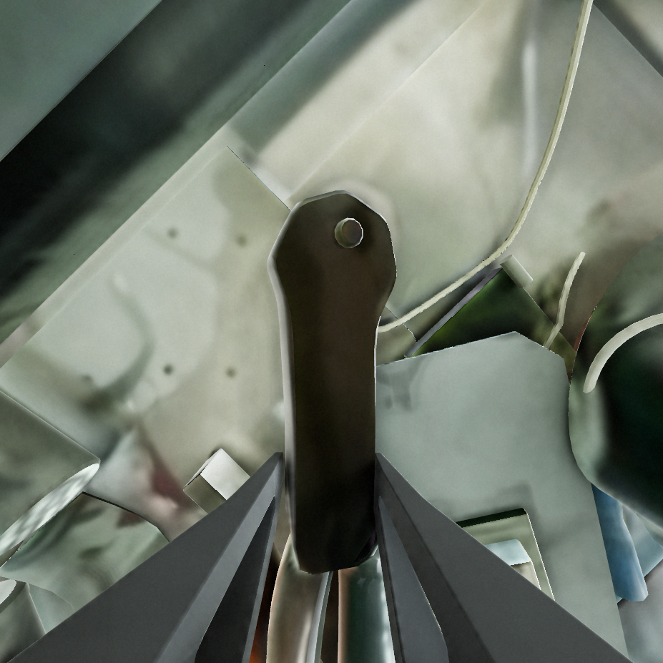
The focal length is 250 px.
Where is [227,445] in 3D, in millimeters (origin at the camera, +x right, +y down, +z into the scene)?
(-49, 55, 122)

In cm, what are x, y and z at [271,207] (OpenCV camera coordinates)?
(-2.7, -5.6, 11.6)

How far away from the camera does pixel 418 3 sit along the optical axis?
0.396 feet

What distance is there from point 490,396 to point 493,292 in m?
0.047

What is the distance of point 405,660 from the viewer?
0.198 ft

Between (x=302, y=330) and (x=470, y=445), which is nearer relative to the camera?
(x=302, y=330)

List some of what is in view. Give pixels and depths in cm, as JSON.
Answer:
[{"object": "large pliers", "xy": [352, 256], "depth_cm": 9.2}, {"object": "thin white wire", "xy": [567, 287], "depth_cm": 10.8}]

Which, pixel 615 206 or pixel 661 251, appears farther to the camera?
pixel 615 206

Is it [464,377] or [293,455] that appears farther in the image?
[464,377]

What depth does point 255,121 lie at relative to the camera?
12.4cm

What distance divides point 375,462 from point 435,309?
76 millimetres

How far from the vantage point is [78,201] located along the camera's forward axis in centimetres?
10.8

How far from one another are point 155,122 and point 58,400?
128 mm

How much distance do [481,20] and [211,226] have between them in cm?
16.0

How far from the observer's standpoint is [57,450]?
103 mm

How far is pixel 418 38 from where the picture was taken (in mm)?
121

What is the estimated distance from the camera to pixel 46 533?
9.9 centimetres

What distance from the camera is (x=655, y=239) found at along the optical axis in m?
0.093
